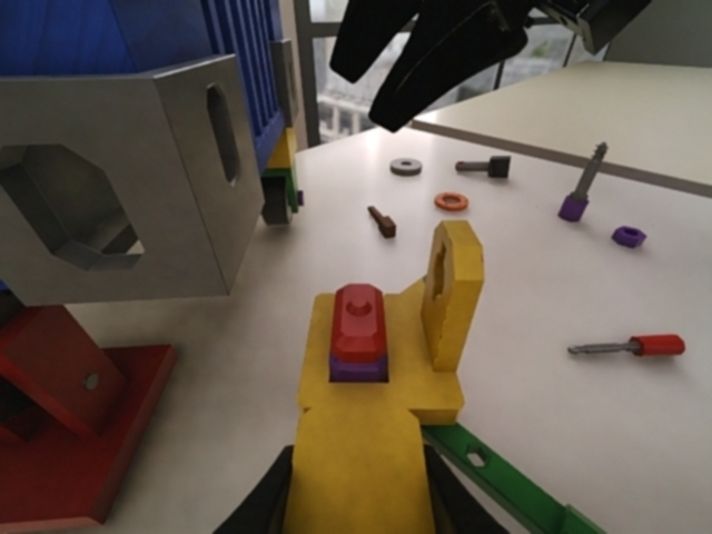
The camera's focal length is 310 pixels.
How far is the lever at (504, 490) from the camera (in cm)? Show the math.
Actual span ≈ 1.4 cm
Opposite edges: (496, 502), (519, 471)
Span in the image = √((519 − 496)² + (502 − 471)²) = 39 px
Depth = focal length × actual span / span in the image = 310 × 1.4 / 39 = 11.1 cm
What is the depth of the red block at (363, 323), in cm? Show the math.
Actual span ≈ 2.1 cm
Opposite edges: (332, 323), (384, 323)
Span in the image = 384 − 332 = 52 px
Depth = focal length × actual span / span in the image = 310 × 2.1 / 52 = 12.5 cm
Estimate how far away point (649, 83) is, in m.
1.013
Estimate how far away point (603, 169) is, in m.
0.492
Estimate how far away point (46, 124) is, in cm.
6.5
